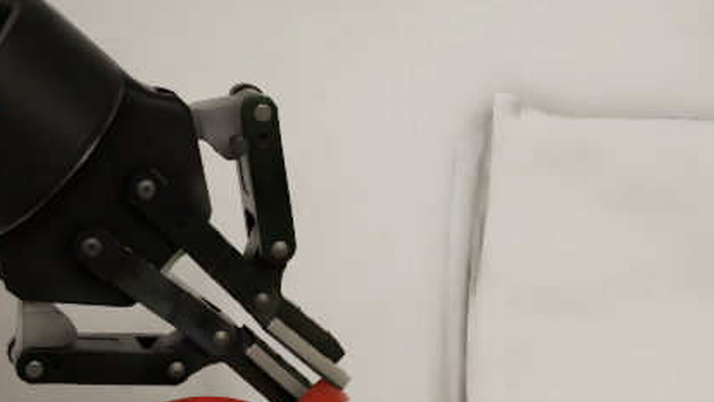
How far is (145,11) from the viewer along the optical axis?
1226mm

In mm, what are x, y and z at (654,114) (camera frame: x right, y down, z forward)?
(112, -33, 1204)

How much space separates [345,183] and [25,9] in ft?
0.740

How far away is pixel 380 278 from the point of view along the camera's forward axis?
1.195 metres

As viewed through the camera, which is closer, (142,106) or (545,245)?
(142,106)

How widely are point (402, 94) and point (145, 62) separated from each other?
0.099 meters

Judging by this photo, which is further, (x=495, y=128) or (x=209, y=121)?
(x=495, y=128)

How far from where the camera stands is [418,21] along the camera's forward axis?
3.998ft

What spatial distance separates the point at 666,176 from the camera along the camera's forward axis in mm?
1180

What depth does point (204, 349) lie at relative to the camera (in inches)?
41.88

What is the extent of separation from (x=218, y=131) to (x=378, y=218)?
6.49 inches

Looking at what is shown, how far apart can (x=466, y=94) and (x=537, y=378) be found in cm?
11.8

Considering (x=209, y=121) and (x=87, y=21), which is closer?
(x=209, y=121)

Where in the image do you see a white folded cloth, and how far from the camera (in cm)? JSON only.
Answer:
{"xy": [697, 245], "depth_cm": 117.1}

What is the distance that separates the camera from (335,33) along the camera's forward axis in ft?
4.001

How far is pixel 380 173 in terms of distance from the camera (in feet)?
3.954

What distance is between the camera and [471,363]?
3.836ft

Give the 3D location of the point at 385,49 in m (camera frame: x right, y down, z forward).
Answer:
(0.011, -0.058, 1.217)
